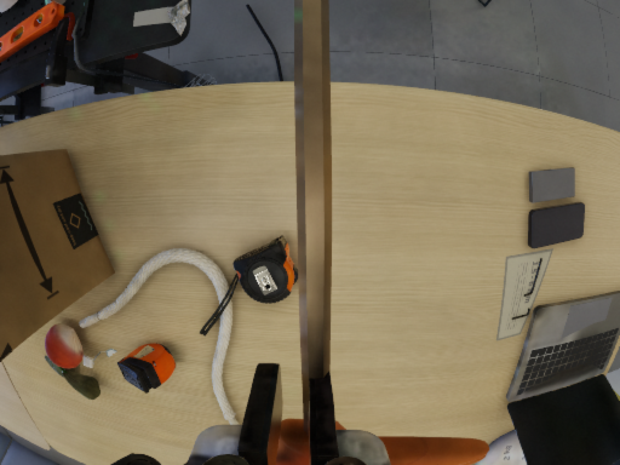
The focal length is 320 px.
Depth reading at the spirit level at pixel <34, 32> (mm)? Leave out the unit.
270
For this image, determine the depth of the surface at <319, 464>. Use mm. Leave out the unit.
61
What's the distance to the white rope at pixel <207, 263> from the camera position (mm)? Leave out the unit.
401
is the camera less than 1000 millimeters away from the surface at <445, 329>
Yes
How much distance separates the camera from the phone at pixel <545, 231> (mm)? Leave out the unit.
377
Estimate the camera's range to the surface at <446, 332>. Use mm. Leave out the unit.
433
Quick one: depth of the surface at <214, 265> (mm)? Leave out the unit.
406
